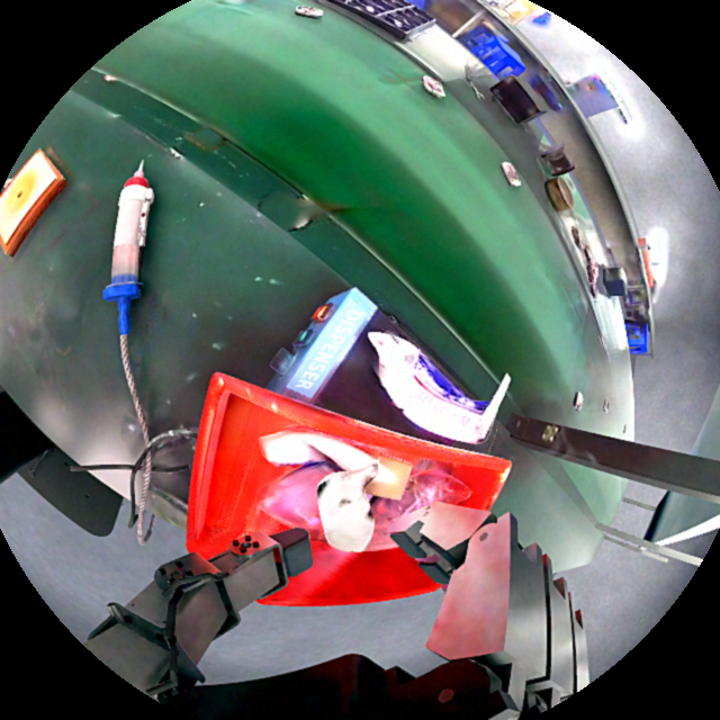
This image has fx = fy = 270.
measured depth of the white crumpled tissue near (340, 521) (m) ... 0.158
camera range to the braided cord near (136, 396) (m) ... 0.182
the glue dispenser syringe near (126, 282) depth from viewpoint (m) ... 0.161
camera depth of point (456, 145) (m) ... 0.339
